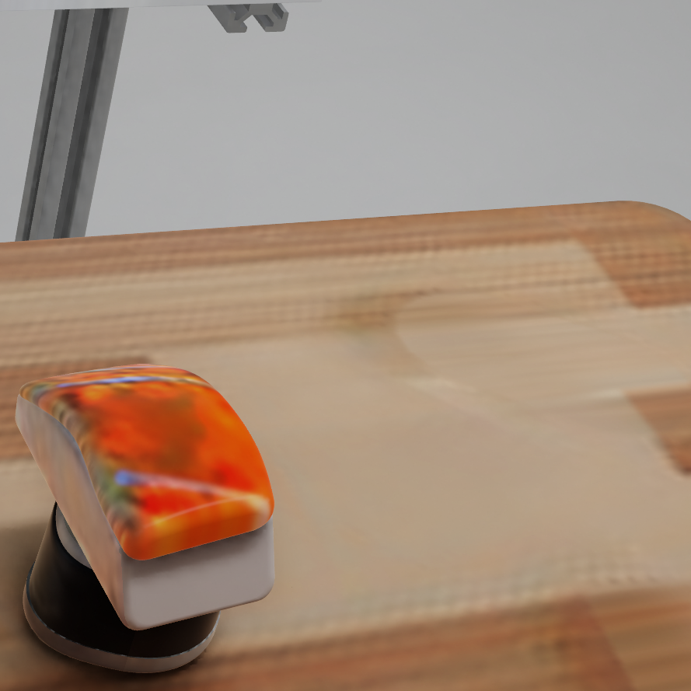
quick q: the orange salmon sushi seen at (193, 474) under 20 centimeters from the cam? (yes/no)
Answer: no
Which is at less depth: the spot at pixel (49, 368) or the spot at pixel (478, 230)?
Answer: the spot at pixel (49, 368)
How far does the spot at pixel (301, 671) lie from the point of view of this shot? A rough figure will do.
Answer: 44 centimeters
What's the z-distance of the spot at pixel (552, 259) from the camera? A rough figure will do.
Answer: 58 centimeters
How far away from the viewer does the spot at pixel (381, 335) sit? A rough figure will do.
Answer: 54 centimeters
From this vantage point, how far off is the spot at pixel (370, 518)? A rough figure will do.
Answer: 48 centimeters
